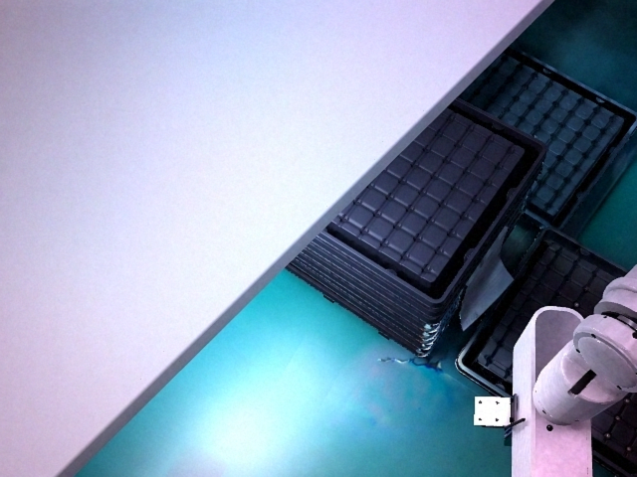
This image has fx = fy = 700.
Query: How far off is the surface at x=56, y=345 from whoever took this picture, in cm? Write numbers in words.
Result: Thirty-four centimetres
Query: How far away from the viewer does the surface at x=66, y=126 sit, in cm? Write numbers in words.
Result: Forty centimetres
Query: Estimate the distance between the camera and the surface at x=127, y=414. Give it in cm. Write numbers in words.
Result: Thirty-four centimetres
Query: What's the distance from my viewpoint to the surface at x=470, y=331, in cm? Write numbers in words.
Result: Eighty-seven centimetres
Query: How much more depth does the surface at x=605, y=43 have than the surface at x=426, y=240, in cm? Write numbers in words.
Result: Thirty-five centimetres
